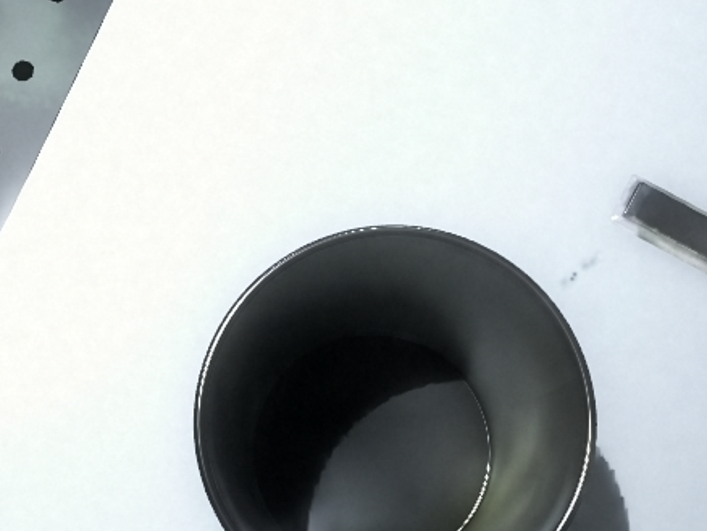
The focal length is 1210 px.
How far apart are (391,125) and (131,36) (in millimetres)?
67

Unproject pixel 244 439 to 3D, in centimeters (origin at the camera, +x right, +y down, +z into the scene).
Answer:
(-2.3, 3.7, 25.8)

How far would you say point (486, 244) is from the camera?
0.954ft

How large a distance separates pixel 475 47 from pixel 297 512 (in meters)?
0.122

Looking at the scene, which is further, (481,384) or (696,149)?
(696,149)

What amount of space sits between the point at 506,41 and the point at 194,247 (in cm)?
9.3

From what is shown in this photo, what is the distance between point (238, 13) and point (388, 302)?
0.089 metres

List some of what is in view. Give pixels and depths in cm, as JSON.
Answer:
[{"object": "steel cup", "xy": [422, 501], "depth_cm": 27.1}]

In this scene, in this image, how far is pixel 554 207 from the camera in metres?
0.294

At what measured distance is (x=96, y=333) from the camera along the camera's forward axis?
281 millimetres

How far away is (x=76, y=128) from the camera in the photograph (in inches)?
11.50

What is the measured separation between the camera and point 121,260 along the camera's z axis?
0.285 m

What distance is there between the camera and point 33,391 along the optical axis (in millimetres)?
277

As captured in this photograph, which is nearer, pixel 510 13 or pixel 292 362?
pixel 292 362

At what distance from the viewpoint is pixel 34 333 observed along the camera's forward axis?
28.0 centimetres

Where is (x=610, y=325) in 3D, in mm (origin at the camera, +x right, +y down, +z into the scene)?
(61, 14, 288)

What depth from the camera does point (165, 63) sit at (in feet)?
0.975
